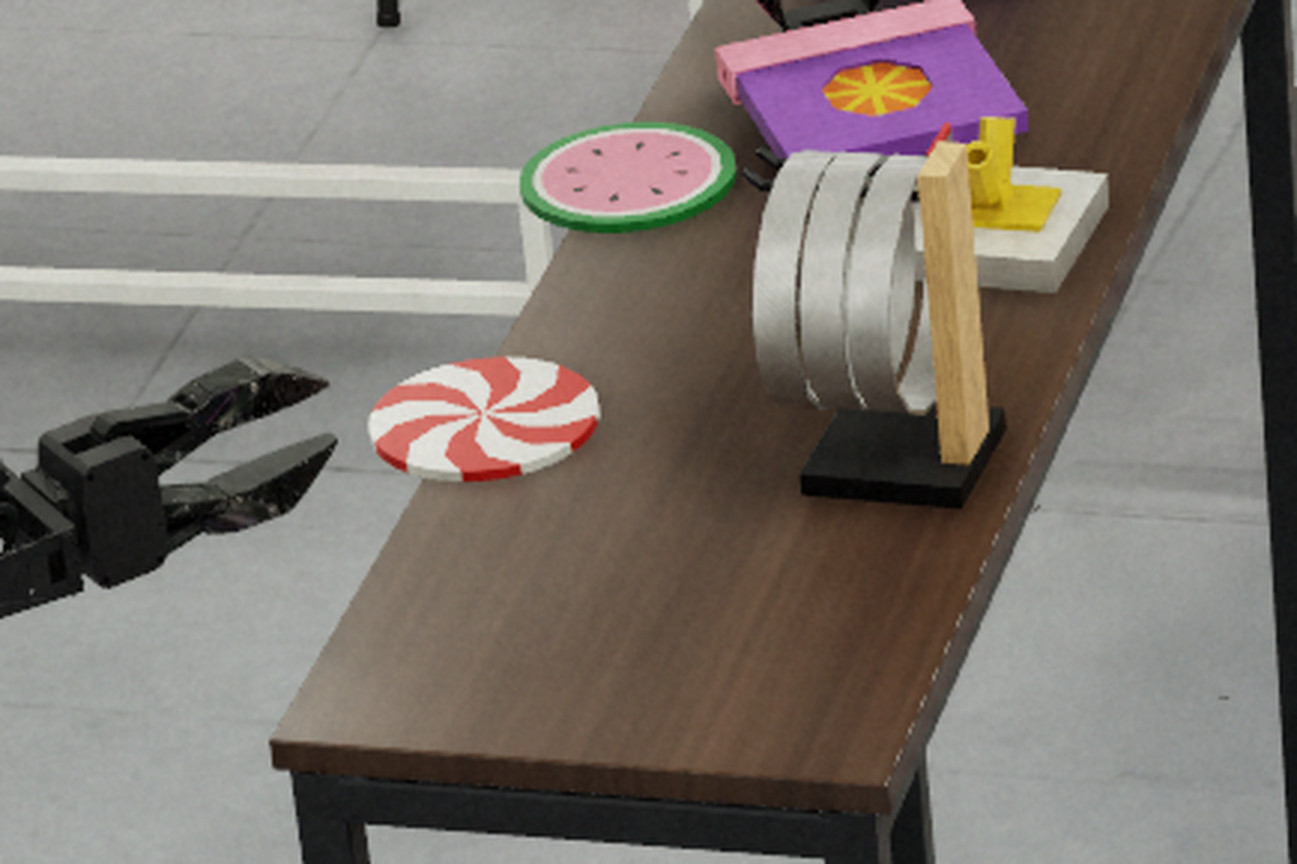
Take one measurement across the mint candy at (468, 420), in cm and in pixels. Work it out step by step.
Real size ~ 13.2 cm
Edge pixels: (370, 420), (596, 420)
Apparent size = 596 - 370 = 226 px
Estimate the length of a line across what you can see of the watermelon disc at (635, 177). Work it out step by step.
Real size ~ 13.2 cm
Edge pixels: (519, 177), (734, 177)
Apparent size = 734 - 519 = 215 px
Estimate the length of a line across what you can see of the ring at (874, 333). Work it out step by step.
Real size ~ 13.6 cm
Edge pixels: (883, 164), (893, 411)
Apparent size = sqrt((893 - 883)**2 + (411 - 164)**2) = 247 px
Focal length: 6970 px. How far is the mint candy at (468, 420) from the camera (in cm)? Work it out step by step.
Depth = focal length * real size / apparent size = 6970 * 13.2 / 226 = 407.1 cm
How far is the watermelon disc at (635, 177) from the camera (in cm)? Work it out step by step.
Depth = focal length * real size / apparent size = 6970 * 13.2 / 215 = 427.9 cm
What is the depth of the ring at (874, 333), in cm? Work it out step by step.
Depth = focal length * real size / apparent size = 6970 * 13.6 / 247 = 383.8 cm
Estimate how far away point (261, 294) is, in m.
5.89
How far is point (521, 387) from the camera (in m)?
4.01
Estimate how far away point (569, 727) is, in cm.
369.5
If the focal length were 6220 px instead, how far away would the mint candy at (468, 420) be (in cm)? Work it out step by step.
Depth = focal length * real size / apparent size = 6220 * 13.2 / 226 = 363.3 cm
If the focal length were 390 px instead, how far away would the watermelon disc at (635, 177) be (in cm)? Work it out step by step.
Depth = focal length * real size / apparent size = 390 * 13.2 / 215 = 23.9 cm
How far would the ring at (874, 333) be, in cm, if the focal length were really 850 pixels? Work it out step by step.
Depth = focal length * real size / apparent size = 850 * 13.6 / 247 = 46.8 cm
